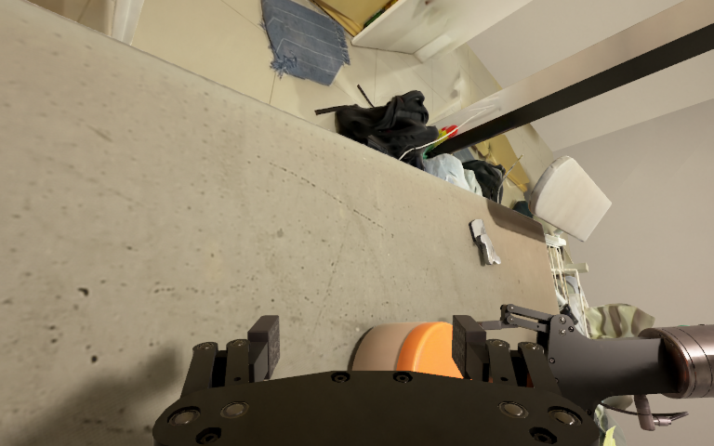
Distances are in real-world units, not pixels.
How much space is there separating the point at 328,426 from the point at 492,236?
0.491 meters

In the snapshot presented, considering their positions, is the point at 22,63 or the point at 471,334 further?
the point at 22,63

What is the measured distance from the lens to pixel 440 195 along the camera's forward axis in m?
0.429

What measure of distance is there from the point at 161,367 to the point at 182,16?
4.556ft

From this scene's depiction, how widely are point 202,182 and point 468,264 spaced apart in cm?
33.7

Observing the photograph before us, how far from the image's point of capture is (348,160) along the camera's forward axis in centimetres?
32.0

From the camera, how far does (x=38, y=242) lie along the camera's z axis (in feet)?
0.512

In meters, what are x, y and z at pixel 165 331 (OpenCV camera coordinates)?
(-0.102, 0.058, 0.184)

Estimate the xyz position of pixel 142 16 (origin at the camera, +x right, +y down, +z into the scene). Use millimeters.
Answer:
(-685, -661, 1096)

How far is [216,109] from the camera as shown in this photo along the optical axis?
0.771 feet

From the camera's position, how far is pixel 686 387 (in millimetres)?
272

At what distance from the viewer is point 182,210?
20.4 centimetres

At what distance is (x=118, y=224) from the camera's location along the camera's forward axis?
7.06 inches

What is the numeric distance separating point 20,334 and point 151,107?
0.433 feet

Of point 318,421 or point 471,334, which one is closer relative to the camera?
point 318,421

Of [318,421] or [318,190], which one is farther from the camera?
[318,190]

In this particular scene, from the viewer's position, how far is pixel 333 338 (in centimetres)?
26.1
